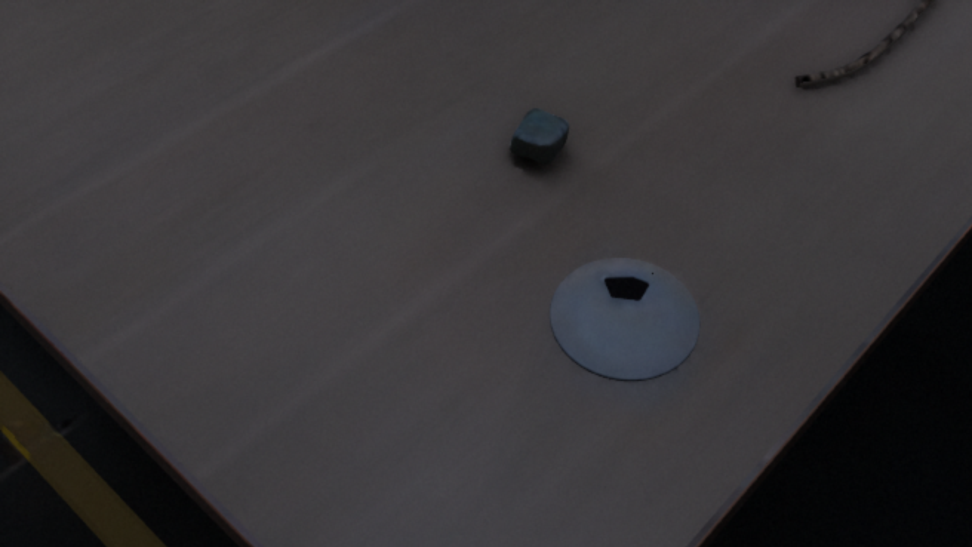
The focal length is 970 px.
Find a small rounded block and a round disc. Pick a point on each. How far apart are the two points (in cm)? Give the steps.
Small rounded block: at (543, 143), depth ≈ 53.3 cm
Round disc: at (661, 315), depth ≈ 49.5 cm
Offset across the image ≈ 11.2 cm
Depth offset = 53.3 - 49.5 = 3.8 cm
Distance = √(offset across the image² + depth offset²) = √(11.2² + 3.8²) = 11.8 cm
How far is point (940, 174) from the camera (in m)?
0.57
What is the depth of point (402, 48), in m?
0.61
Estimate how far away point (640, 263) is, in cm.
51.4
